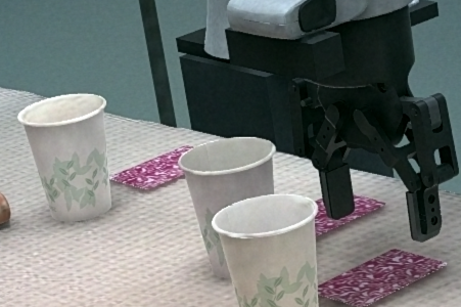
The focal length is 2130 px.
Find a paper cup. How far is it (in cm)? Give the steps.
Position in the image: (60, 143)
Edges: (61, 96), (68, 221)
Apparent size = sqrt((68 - 61)^2 + (221 - 96)^2) = 125 px
Actual size: about 10.6 cm
Depth = focal length * actual size / apparent size = 2130 * 10.6 / 125 = 180.6 cm
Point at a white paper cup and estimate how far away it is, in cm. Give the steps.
Position in the image: (269, 266)
Edges: (229, 271), (316, 270)
Apparent size = sqrt((316 - 229)^2 + (271 - 270)^2) = 87 px
Actual size: about 5.9 cm
Depth = focal length * actual size / apparent size = 2130 * 5.9 / 87 = 144.4 cm
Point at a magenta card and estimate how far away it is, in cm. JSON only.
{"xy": [143, 173], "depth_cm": 180.7}
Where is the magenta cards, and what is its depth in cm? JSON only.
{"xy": [393, 275], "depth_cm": 152.5}
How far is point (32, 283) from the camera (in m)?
1.622
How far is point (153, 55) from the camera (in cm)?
292.6
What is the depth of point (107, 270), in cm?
162.4
